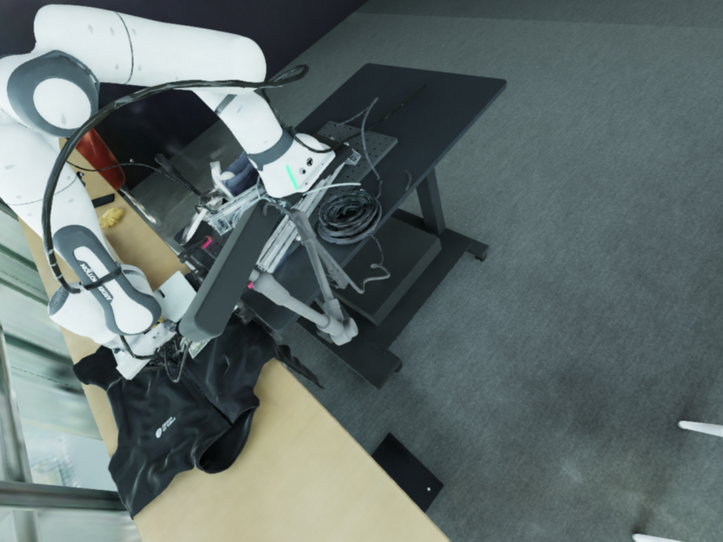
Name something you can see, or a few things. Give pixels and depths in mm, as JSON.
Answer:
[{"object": "coiled black cable", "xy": [335, 205], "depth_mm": 968}]

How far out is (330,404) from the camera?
5.129 ft

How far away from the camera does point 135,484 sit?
33.30 inches

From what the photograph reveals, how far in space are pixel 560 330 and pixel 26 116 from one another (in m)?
1.641

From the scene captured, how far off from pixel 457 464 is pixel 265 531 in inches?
31.52

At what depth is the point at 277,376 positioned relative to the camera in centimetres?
91.7

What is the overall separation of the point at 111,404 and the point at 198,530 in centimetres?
42.3

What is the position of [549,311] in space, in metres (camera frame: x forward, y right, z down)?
(1.496, 0.781, 0.170)

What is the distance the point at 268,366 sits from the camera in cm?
94.1

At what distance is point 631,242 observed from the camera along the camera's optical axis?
5.095ft

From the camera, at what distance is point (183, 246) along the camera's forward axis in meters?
1.126

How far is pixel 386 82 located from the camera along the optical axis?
4.260 feet

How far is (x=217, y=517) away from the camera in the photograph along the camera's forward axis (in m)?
0.769

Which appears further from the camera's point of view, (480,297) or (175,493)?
(480,297)

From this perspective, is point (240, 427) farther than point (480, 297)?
No

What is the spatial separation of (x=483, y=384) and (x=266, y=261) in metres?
1.000

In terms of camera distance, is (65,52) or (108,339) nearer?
(65,52)

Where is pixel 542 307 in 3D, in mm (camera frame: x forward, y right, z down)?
(1514, 759, 155)
